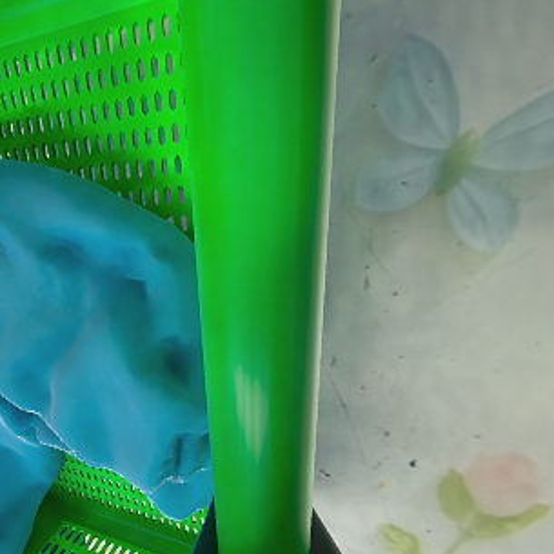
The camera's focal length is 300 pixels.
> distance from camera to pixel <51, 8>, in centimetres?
13.8
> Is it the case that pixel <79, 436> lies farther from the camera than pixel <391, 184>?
No.
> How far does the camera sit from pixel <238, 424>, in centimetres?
3.7
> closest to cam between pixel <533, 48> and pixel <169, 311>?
pixel <169, 311>
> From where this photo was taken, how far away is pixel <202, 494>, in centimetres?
13.2
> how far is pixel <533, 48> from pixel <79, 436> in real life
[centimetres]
26.8
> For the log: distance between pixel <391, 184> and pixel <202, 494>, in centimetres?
19.8
